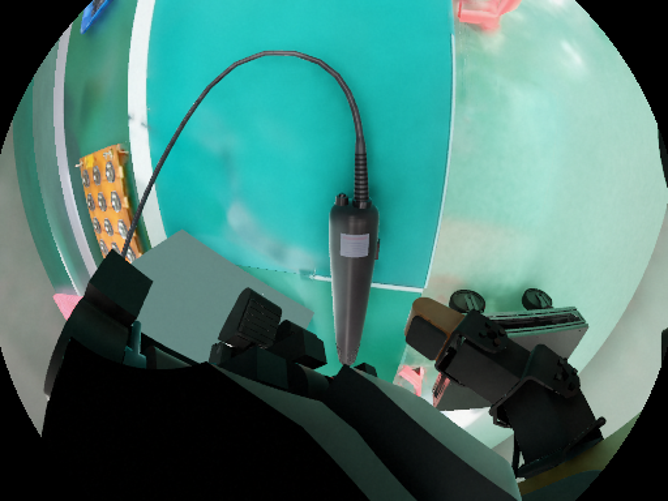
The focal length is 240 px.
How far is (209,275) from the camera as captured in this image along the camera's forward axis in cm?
21.0

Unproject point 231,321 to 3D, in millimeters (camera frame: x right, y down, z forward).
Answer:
(-53, 37, 112)

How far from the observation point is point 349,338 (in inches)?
8.53

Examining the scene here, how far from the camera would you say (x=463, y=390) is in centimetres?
77.5

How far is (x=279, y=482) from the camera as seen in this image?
17mm

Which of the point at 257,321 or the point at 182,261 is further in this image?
the point at 182,261

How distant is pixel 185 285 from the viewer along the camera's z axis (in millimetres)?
187

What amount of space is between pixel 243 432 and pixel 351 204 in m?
0.157

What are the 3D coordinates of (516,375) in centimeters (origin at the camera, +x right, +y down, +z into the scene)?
(8.1, 5.6, 7.5)

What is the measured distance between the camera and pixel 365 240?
16.0cm

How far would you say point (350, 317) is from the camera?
0.654ft

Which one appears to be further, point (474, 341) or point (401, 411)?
point (474, 341)

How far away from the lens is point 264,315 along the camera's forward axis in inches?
4.63

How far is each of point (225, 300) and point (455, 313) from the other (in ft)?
0.611

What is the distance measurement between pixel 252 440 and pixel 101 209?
0.403 metres

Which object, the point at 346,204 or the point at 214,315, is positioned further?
the point at 214,315

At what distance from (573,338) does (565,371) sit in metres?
1.021
